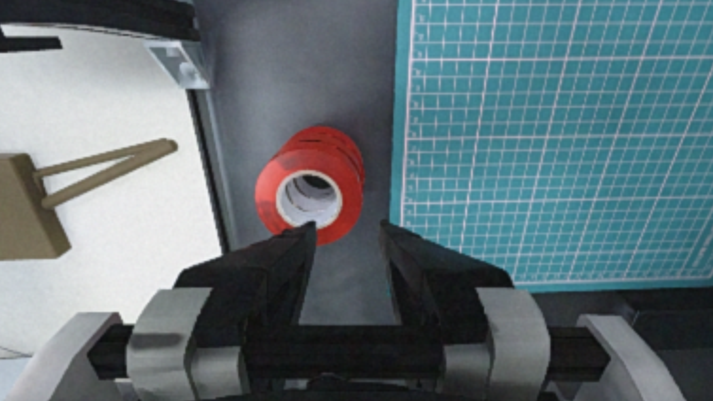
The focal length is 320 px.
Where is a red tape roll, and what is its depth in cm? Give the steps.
Location: (297, 156)
Endpoints: (257, 177), (360, 204)
Apparent size = √((360 - 257)² + (204 - 177)²) = 106 px
Real size ≈ 5.9 cm
Depth = focal length × real size / apparent size = 320 × 5.9 / 106 = 17.8 cm
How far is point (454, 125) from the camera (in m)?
0.218
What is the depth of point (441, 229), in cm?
25.2
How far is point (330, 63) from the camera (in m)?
0.201
